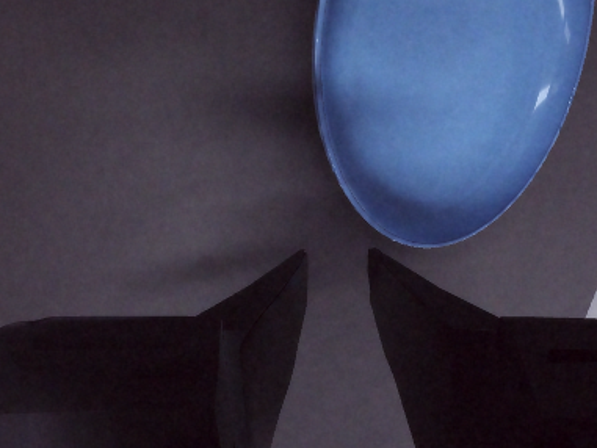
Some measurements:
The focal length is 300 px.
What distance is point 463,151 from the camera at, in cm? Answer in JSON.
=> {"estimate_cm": 19.4}
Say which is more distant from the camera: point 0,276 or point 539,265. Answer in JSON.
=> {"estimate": "point 539,265"}
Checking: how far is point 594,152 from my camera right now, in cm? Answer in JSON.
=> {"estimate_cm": 27.8}
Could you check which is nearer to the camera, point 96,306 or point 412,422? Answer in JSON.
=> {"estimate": "point 412,422"}
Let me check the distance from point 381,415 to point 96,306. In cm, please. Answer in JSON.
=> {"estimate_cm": 26.3}
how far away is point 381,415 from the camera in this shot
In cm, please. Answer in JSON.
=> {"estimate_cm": 28.0}
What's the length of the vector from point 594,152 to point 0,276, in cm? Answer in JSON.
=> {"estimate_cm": 45.5}
